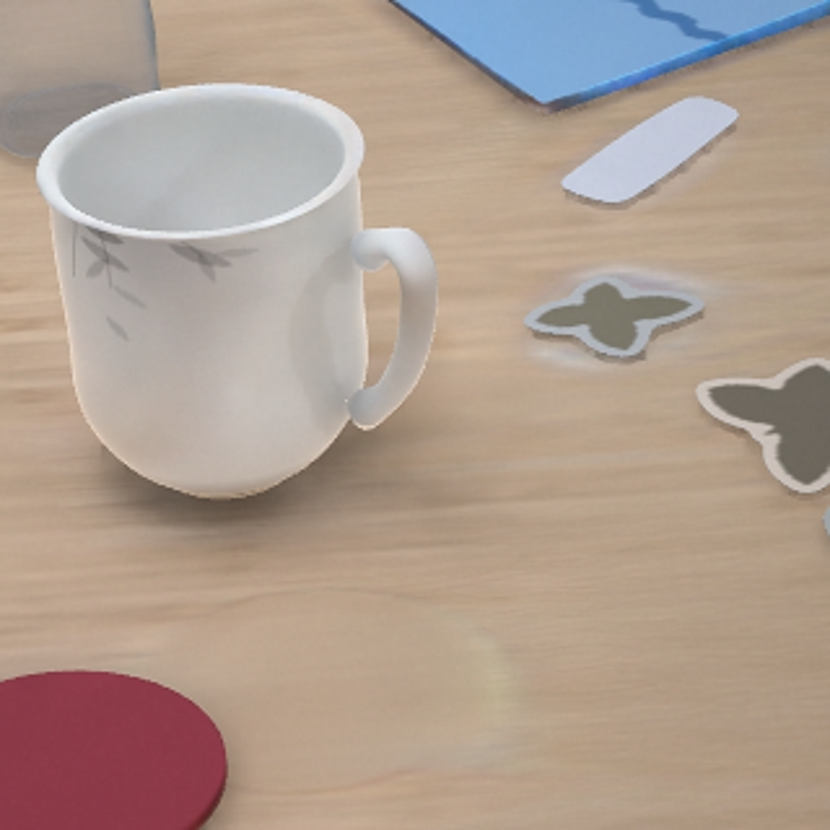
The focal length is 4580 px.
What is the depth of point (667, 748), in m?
1.23
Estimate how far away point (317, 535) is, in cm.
133.1
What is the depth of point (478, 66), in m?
1.57
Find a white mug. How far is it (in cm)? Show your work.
Pixel: (208, 304)
Opposite edges: (211, 86), (283, 479)
Size in the image = √((283 − 211)² + (479 − 86)²) = 400 px
True size ≈ 11.9 cm
Depth = focal length × true size ÷ size in the image = 4580 × 11.9 ÷ 400 = 136.3 cm
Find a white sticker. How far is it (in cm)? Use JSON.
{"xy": [649, 143], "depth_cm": 150.9}
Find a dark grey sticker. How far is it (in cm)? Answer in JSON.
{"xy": [810, 418], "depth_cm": 135.8}
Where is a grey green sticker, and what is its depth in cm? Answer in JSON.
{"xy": [597, 312], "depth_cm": 142.0}
